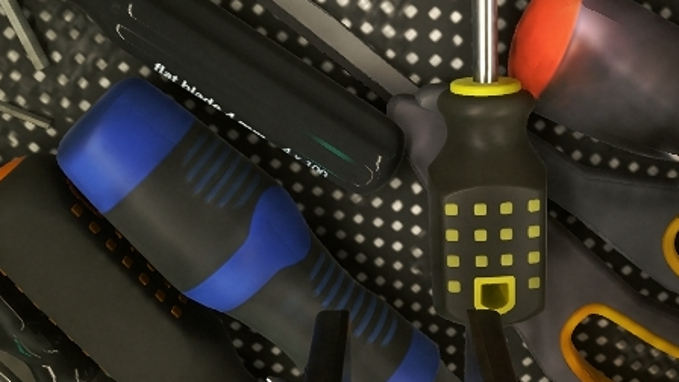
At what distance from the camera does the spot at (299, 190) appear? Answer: 281 millimeters
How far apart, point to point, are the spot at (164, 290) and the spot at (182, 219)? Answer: 34 millimeters
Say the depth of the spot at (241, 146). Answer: 277 millimeters
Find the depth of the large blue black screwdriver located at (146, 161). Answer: 243 millimeters
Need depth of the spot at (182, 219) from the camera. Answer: 246 millimeters
